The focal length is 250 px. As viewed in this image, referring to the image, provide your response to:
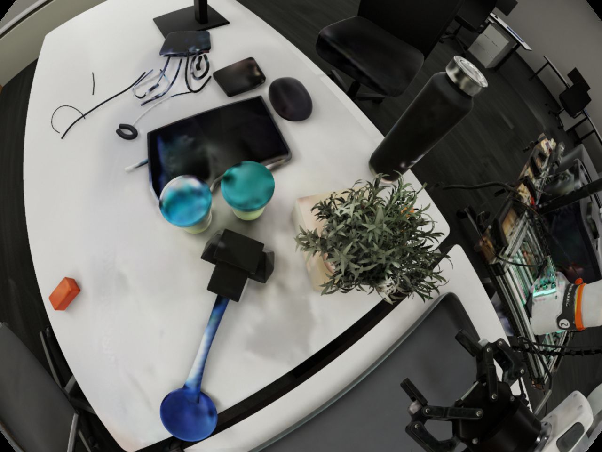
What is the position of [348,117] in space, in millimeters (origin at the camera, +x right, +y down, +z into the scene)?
(101, -230, 494)

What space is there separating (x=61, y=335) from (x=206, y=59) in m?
0.636

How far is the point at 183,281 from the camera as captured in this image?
0.340 m

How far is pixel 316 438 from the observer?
0.951 feet

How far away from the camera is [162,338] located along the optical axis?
12.09 inches

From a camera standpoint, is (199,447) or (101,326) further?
(101,326)

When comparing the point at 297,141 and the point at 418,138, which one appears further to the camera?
the point at 297,141

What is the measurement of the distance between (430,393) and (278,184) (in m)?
0.466

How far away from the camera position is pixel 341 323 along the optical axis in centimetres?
36.6

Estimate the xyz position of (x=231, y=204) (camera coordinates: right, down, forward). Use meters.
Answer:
(-0.088, -0.027, 0.310)

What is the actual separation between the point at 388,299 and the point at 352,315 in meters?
0.176

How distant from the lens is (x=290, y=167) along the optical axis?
1.409ft

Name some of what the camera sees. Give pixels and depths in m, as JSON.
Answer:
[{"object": "potted plant", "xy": [357, 253], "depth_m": 0.228}, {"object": "black flat box", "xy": [228, 79], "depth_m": 0.450}, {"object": "black flask", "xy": [407, 138], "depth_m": 0.339}]

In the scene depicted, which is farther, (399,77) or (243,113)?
(399,77)

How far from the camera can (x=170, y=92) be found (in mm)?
435

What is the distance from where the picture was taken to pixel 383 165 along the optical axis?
0.415m

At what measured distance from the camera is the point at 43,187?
12.56 inches

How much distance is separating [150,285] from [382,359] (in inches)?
14.46
